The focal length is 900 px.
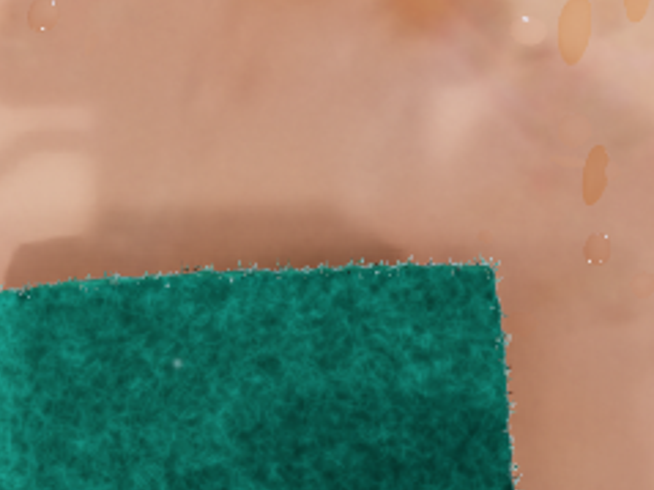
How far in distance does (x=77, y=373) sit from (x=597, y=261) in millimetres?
79

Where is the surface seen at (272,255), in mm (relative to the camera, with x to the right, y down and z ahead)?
(-9, 2, 137)

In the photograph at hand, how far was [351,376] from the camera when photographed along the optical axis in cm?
10.7

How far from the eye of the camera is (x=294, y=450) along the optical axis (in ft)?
0.345

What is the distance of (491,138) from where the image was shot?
142 millimetres

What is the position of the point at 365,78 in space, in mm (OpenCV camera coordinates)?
(6, -26, 142)

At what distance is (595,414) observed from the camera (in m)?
0.136

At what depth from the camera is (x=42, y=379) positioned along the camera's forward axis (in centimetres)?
10.4

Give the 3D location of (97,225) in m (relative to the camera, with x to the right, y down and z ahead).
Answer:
(-0.036, -0.003, 0.136)

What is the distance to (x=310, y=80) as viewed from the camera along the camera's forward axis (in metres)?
0.141

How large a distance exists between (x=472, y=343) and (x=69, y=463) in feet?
0.163

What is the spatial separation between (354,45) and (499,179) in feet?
0.101

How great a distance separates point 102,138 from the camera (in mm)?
138

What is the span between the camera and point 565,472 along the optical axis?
0.441 feet

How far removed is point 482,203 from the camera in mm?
140
